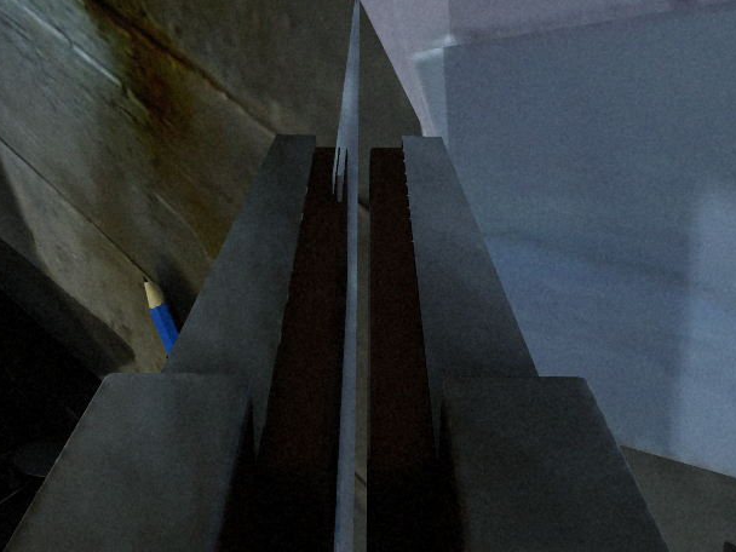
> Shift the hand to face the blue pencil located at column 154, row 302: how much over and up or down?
left: 10.6 centimetres, down: 17.7 centimetres
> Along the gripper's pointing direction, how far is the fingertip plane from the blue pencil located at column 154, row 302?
30.3 centimetres
